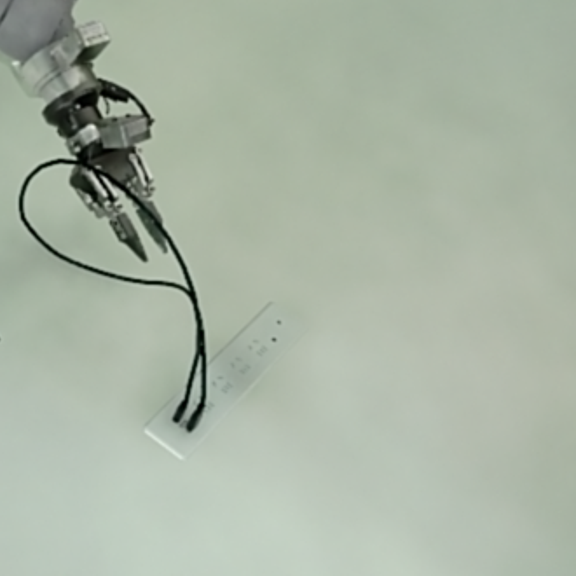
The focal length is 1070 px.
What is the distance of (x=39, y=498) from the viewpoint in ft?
3.489

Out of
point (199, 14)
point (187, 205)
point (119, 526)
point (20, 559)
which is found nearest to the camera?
point (20, 559)

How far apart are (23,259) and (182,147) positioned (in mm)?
360

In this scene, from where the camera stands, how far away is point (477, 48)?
2.095m

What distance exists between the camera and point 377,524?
3.925 feet

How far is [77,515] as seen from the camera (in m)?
1.066

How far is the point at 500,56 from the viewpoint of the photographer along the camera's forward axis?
210.0 cm

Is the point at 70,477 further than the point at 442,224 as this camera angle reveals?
No

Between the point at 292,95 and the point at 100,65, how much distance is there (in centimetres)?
32.2

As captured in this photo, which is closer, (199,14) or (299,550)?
(299,550)

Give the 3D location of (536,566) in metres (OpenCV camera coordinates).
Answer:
(0.278, 0.313, 1.236)

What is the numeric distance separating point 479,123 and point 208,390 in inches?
34.54

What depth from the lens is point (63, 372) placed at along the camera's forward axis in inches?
46.73

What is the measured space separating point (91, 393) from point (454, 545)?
0.439 m

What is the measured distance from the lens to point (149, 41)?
67.96 inches

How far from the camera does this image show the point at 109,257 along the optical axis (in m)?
1.342

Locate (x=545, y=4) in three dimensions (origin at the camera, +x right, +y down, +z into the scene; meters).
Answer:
(0.546, -0.605, 2.345)
